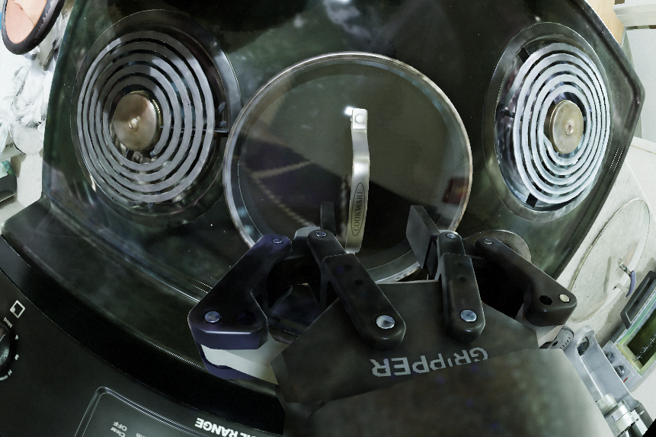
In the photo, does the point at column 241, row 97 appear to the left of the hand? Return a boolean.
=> True
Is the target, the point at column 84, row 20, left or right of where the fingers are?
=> Left.
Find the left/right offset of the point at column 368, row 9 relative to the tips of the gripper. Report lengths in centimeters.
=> Right: 1.1 cm.
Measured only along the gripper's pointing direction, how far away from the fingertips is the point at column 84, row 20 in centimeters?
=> ~10.8 cm.
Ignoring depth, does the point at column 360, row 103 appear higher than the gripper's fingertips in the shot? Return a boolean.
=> True.
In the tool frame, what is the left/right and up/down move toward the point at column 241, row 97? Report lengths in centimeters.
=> Left: 10.4 cm, up: 6.8 cm.
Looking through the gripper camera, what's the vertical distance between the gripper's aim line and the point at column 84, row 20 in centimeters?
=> Up: 18.6 cm.
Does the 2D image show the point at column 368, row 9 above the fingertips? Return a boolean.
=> True.
